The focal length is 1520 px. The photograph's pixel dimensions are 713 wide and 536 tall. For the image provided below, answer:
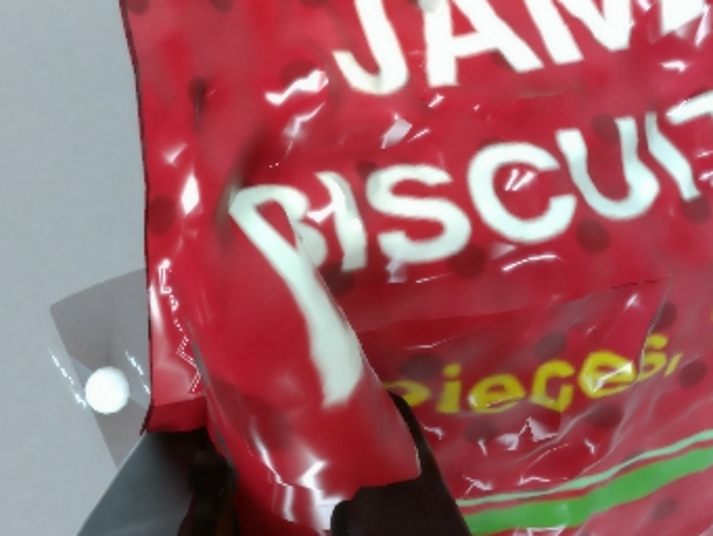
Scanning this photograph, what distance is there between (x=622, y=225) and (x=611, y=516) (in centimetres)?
2.5

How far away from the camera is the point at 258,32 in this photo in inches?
3.73

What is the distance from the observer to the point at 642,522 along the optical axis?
11.4cm

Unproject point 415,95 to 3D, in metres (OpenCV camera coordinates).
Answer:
(0.004, -0.011, 0.097)

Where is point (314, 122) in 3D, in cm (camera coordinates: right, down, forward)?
(-0.3, -0.9, 9.4)

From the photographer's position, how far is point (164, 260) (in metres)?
0.087

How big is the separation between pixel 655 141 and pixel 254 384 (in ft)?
0.116

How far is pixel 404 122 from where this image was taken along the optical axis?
0.095 m

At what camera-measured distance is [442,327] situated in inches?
3.68

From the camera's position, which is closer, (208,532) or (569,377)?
(208,532)

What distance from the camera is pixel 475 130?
96 mm

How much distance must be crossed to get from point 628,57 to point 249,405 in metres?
0.037

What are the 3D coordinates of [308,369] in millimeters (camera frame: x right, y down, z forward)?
(-3, 6, 84)

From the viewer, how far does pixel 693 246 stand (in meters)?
0.100

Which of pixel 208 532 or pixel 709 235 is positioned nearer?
pixel 208 532

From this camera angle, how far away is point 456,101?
0.097 meters

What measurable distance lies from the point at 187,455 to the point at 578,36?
39 mm

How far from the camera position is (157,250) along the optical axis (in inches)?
3.42
